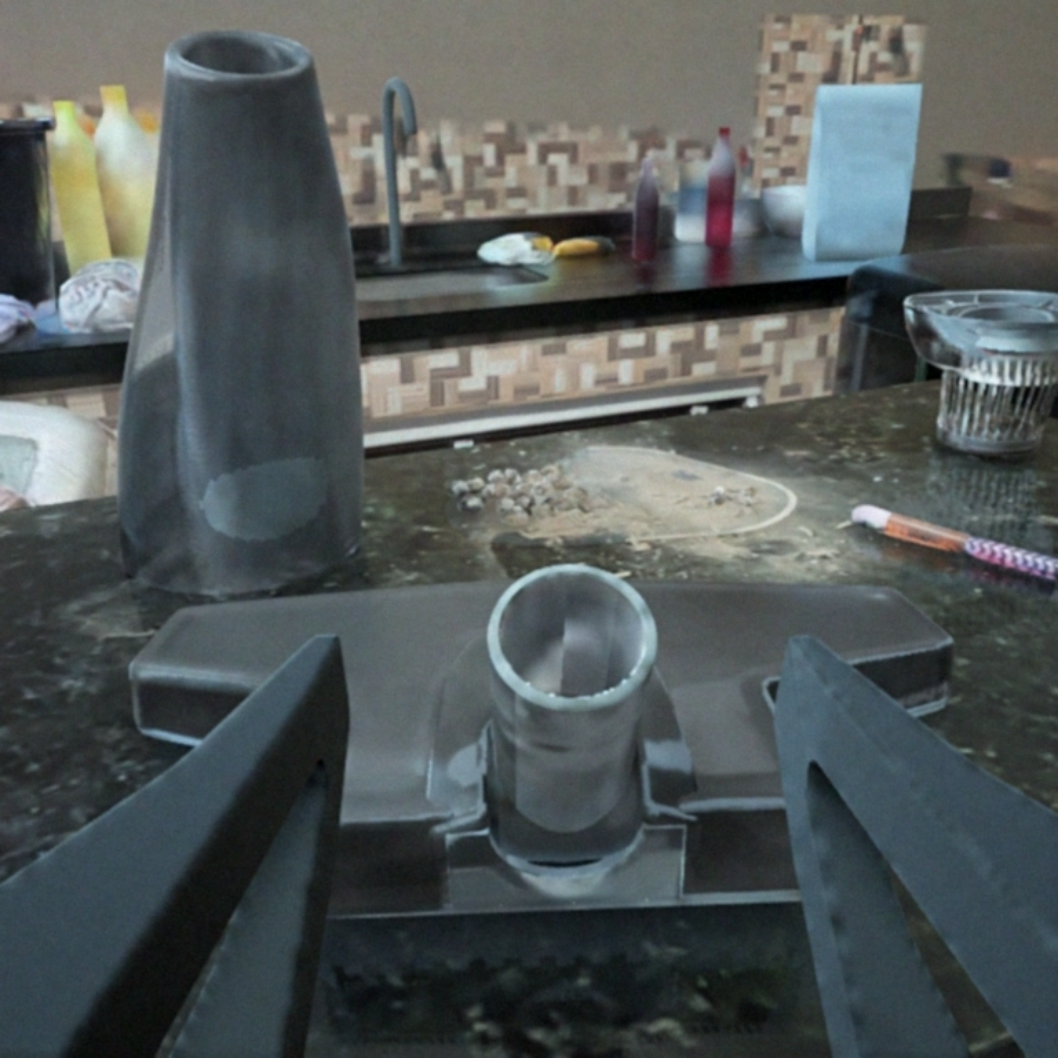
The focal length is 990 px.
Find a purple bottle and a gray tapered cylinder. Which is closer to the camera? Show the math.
Purple bottle: at (648, 212), depth ≈ 181.0 cm
Gray tapered cylinder: at (234, 411), depth ≈ 34.0 cm
Depths: 34.0 < 181.0
Closer: gray tapered cylinder
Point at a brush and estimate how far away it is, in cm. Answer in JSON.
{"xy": [874, 522], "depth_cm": 40.0}
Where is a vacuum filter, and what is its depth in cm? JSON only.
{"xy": [1015, 327], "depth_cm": 44.9}
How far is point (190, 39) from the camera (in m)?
0.306
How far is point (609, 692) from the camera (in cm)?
16.0
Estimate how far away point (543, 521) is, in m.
0.416
